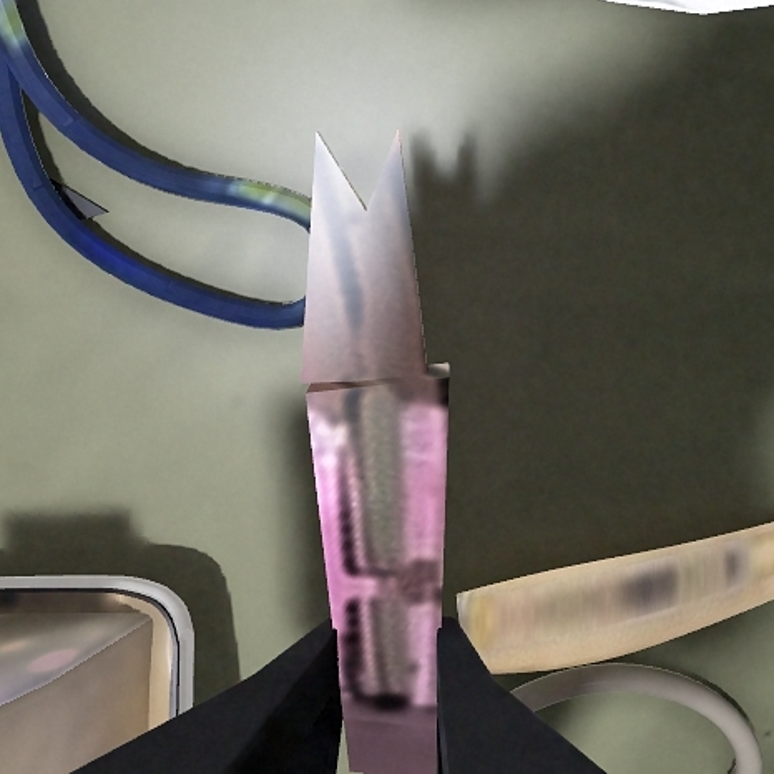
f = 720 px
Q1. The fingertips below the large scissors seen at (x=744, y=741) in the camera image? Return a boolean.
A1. False.

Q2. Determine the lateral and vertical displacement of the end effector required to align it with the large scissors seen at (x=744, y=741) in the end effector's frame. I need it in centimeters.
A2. Adjust 9.5 centimeters to the right and 7.3 centimeters down.

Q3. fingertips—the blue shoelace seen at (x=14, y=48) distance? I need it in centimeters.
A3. roughly 14.6 centimeters

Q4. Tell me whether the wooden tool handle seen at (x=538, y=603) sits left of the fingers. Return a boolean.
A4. false

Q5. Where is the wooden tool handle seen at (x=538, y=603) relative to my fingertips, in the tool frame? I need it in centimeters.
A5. In the gripper's own frame, the offset from the fingertips to the wooden tool handle seen at (x=538, y=603) is 3.3 centimeters to the right, 2.0 centimeters down and 4.2 centimeters forward.

